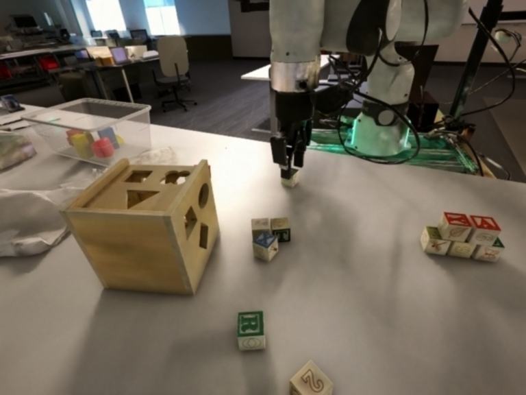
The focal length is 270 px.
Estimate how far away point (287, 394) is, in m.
0.28
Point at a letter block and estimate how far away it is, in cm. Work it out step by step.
Pixel: (429, 245)
Opposite edges: (433, 253), (437, 228)
Size in pixels = √((437 - 433)² + (253 - 228)²) = 25 px
Physical size ≈ 4.0 cm
Distance from the camera = focal length × physical size / size in pixels = 270 × 4.0 / 25 = 43.2 cm
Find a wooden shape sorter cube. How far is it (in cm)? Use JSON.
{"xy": [112, 234], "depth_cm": 33.1}
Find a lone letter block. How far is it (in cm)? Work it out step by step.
Pixel: (251, 339)
Opposite edges: (237, 331), (264, 329)
Size in pixels = √((264 - 237)² + (331 - 329)²) = 27 px
Physical size ≈ 3.0 cm
Distance from the camera = focal length × physical size / size in pixels = 270 × 3.0 / 27 = 30.0 cm
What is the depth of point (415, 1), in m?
0.58
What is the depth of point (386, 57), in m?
0.66
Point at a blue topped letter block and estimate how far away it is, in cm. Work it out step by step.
Pixel: (262, 249)
Opposite edges: (259, 257), (270, 234)
Size in pixels = √((270 - 259)² + (257 - 234)²) = 25 px
Physical size ≈ 4.1 cm
Distance from the camera = focal length × physical size / size in pixels = 270 × 4.1 / 25 = 44.3 cm
